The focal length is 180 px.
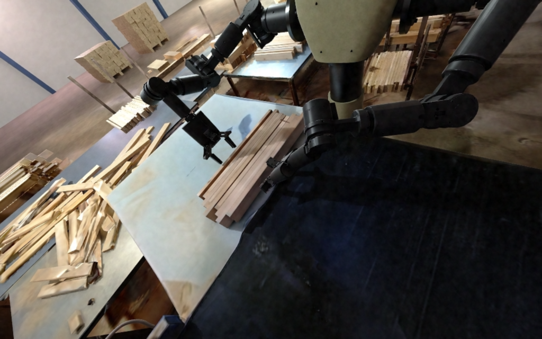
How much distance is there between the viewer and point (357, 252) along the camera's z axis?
1.623 feet

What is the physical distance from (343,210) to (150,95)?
74.1 cm

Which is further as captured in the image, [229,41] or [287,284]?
[229,41]

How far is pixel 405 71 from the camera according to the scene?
4.595 feet

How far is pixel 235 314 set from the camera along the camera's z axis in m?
0.50

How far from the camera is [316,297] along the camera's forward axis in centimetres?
46.6

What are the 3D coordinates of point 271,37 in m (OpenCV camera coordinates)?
(0.001, -0.614, 0.837)

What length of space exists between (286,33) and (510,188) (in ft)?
7.35

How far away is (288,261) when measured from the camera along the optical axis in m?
0.54

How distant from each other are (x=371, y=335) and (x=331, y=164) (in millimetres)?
475

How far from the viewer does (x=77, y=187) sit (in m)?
1.50

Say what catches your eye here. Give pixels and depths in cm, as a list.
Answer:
- tan plank (225, 163): 73.6 cm
- wooden plank (271, 142): 72.7 cm

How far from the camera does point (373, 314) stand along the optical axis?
416 mm

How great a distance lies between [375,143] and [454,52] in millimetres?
320

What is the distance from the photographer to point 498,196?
0.47 metres

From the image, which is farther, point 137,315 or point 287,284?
point 137,315

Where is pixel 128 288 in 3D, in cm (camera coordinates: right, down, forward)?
(-132.7, 111.1, 166.7)

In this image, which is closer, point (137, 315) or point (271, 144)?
point (271, 144)
